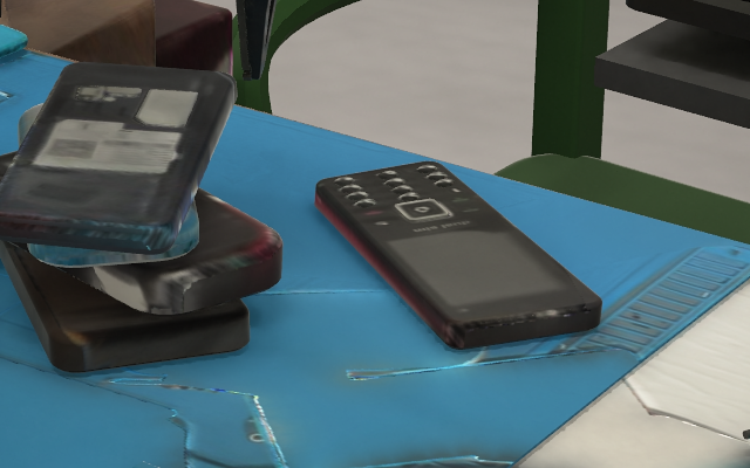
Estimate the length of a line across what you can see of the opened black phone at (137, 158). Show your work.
Physical size: about 6.2 cm
Edges: (18, 147), (207, 165)
Size in pixels = sqrt((207 - 18)^2 + (165 - 147)^2) = 190 px
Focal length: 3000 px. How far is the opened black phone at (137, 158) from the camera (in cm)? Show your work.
Depth = focal length * physical size / size in pixels = 3000 * 6.2 / 190 = 97.9 cm
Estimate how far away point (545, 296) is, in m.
0.988
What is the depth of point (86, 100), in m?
1.025
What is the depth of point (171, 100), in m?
1.024
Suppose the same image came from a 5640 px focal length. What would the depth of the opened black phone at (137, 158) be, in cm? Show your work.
Depth = focal length * physical size / size in pixels = 5640 * 6.2 / 190 = 184.0 cm
